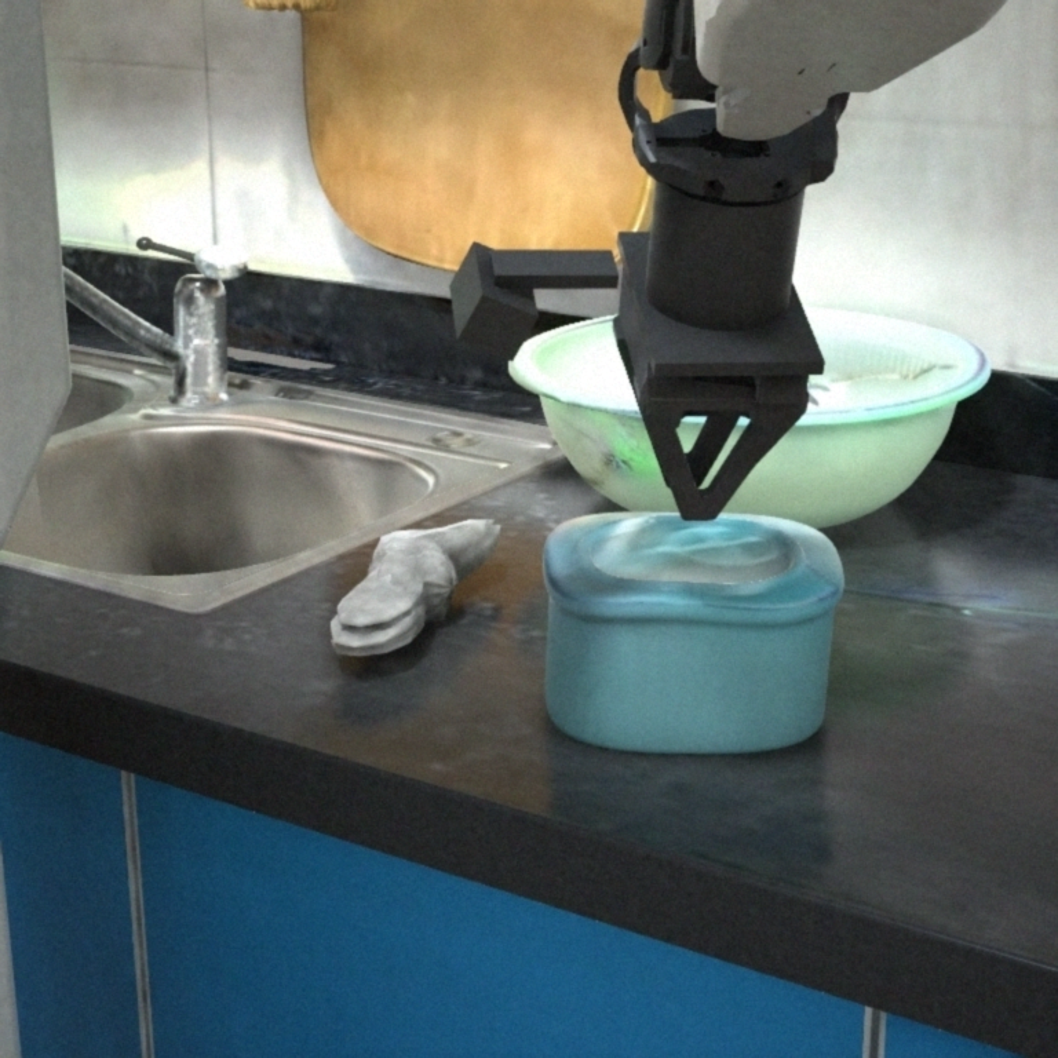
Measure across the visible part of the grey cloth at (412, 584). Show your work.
True size ≈ 4.7 cm
Edges: (373, 555), (447, 610)
Size in pixels = sqrt((447 - 373)^2 + (610 - 555)^2) = 92 px
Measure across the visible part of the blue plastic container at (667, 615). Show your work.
True size ≈ 12.5 cm
Edges: (547, 633), (831, 633)
Size in pixels = 831 - 547 = 284 px
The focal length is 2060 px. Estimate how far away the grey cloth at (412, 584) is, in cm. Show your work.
Distance = focal length * true size / size in pixels = 2060 * 4.7 / 92 = 105.2 cm
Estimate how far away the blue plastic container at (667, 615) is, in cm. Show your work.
Distance = focal length * true size / size in pixels = 2060 * 12.5 / 284 = 90.7 cm
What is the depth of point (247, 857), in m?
0.978
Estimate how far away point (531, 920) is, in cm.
88.6
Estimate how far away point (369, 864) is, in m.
0.932
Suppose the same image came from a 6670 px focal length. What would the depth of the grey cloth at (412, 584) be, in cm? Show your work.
Distance = focal length * true size / size in pixels = 6670 * 4.7 / 92 = 340.8 cm
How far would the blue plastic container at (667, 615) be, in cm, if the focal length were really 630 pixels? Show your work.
Distance = focal length * true size / size in pixels = 630 * 12.5 / 284 = 27.7 cm
